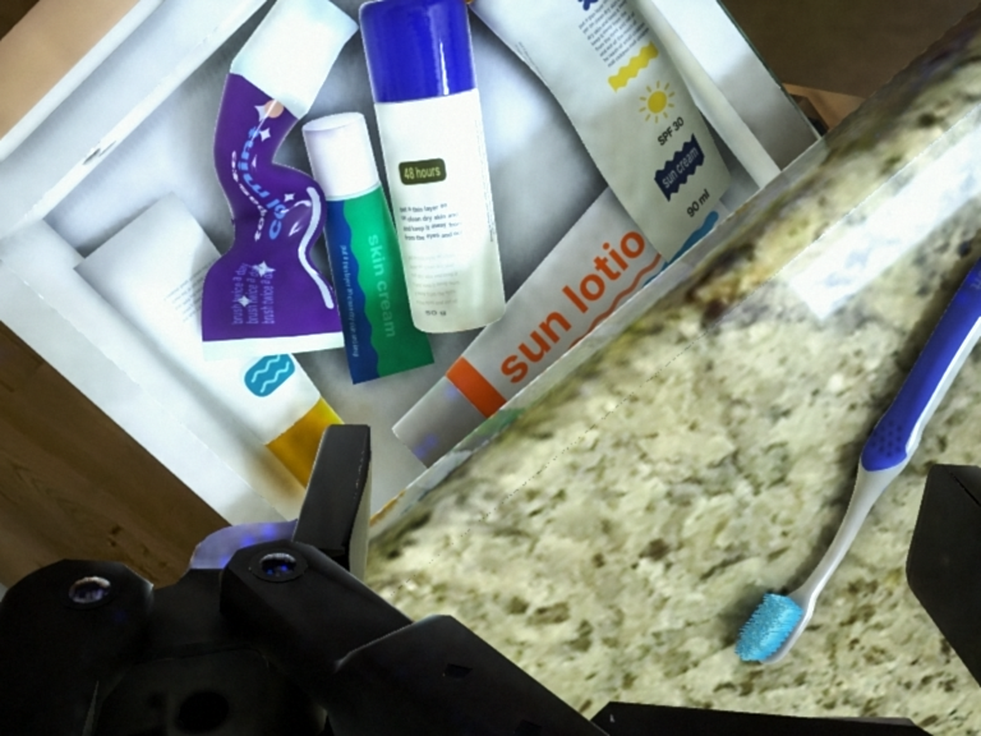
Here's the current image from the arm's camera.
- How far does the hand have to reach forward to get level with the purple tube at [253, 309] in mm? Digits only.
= 206
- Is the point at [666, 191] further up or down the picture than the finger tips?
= up
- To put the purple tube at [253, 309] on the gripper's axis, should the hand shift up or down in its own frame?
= down
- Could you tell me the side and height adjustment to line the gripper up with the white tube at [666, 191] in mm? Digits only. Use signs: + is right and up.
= [47, 0]
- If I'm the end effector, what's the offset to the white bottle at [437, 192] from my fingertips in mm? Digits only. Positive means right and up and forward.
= [-39, 5, 203]
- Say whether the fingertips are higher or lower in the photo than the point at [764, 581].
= higher
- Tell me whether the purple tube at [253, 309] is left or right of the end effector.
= left
